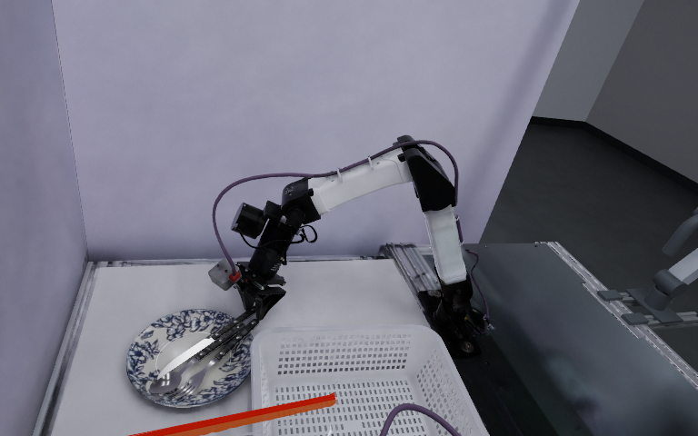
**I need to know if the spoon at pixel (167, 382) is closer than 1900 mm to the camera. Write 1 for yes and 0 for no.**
1

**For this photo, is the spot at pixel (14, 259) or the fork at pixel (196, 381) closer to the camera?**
The spot at pixel (14, 259).

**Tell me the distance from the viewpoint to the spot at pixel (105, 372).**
766 mm.

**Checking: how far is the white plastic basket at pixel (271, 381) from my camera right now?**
800 mm.

